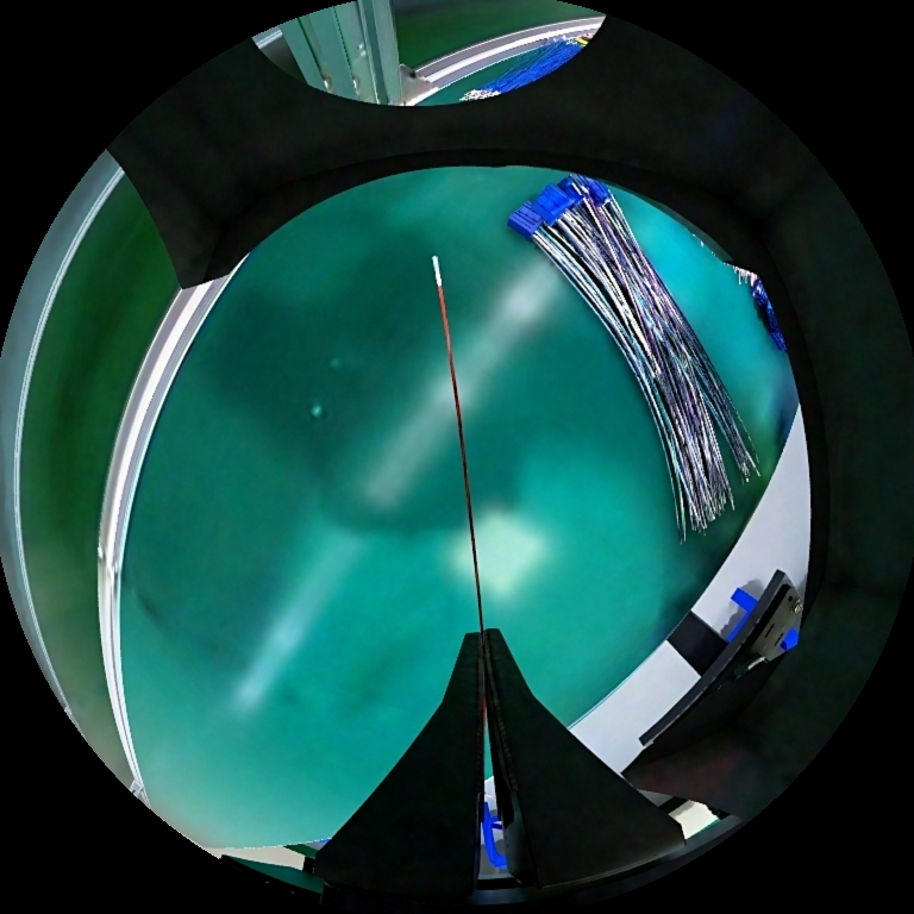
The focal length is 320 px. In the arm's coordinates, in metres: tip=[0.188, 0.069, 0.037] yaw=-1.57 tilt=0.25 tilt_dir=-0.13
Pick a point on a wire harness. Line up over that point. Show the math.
Wire harness: at (600, 191)
Spot straight below the gripper: (469, 549)
Gap right in the image ≈ 0.093 m
Gap up in the image ≈ 0.209 m
Image right, in the arm's axes = (cos(yaw), sin(yaw)) = (cos(-1.57), sin(-1.57)) = (0.001, -1.000)
Image up, in the arm's axes = (-sin(yaw), cos(yaw)) = (1.000, 0.001)
Move = gap right * image right + gap up * image up = 0.093 * (0.001, -1.000) + 0.209 * (1.000, 0.001) = (0.209, -0.093) m
Goal = tip + move = (0.188, 0.069) + (0.209, -0.093) = (0.397, -0.024) m
Length of the move = sqrt(0.209^2 + (-0.093)^2) = 0.229 m
Lined up to begin with (within 0.02 m)? 0.229 >= 0.02, so no
